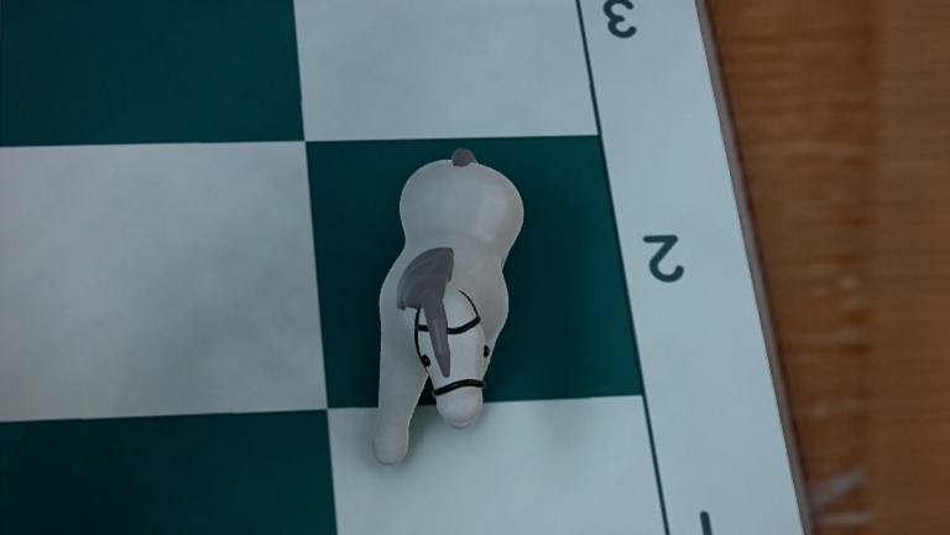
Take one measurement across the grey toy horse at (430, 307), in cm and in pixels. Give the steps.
Physical size ≈ 2.1 cm
Endpoints: (379, 299), (505, 320)
Apparent size = sqrt((505 - 379)^2 + (320 - 299)^2) = 128 px
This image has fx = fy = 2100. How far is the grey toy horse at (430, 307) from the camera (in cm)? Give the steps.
Depth = focal length * physical size / apparent size = 2100 * 2.1 / 128 = 34.5 cm
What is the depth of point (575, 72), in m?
0.416
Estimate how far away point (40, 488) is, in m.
0.356
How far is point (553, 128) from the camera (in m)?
0.408
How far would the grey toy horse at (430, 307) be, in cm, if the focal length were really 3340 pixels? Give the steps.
Depth = focal length * physical size / apparent size = 3340 * 2.1 / 128 = 54.8 cm
